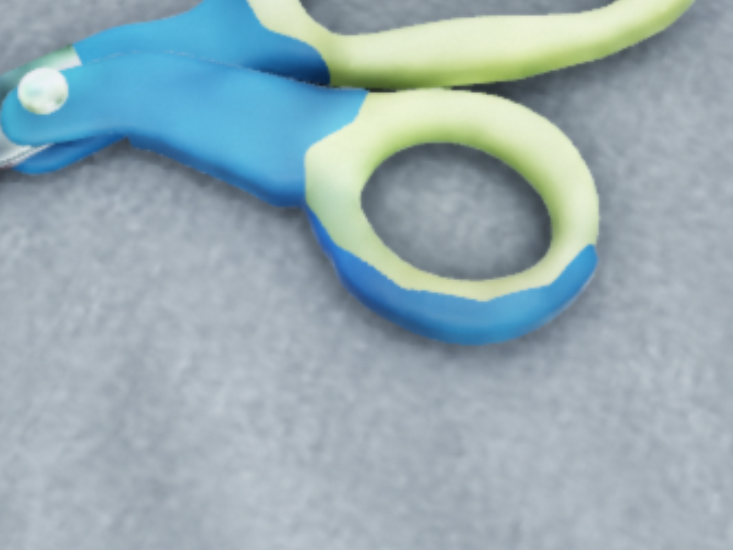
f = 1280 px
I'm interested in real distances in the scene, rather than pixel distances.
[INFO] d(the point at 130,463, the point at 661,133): 10.7 centimeters.
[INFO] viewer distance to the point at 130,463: 20.3 centimeters.
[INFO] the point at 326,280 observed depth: 21.6 centimeters.
